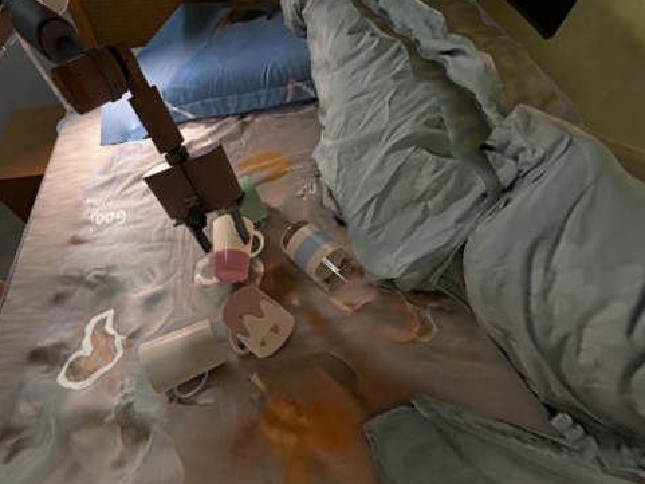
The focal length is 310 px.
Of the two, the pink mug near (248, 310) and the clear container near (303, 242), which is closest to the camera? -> The pink mug
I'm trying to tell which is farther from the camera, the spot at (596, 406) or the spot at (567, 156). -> The spot at (567, 156)
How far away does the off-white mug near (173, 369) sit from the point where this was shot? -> Roughly 391 mm
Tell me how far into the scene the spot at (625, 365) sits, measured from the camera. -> Roughly 368 mm
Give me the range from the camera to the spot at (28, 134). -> Roughly 840 mm
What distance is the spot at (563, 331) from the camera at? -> Roughly 411 mm
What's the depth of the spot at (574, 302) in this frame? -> Roughly 403 mm
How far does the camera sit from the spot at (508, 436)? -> Roughly 413 mm
